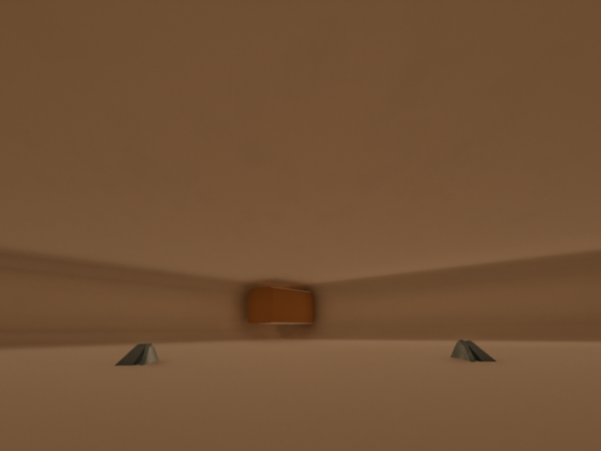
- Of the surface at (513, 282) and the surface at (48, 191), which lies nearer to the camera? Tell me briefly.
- Should be the surface at (48, 191).
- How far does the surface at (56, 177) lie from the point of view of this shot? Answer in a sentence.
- Its depth is about 11.6 centimetres.
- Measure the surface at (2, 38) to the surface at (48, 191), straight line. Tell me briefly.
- approx 8.0 centimetres
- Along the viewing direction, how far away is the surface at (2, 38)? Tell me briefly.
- 6.1 centimetres or so.
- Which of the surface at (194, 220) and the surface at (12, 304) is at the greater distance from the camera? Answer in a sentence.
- The surface at (12, 304) sits farther back.
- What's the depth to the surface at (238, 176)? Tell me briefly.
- Around 11.8 centimetres.
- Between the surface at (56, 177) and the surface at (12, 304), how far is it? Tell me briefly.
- 16.2 centimetres or so.
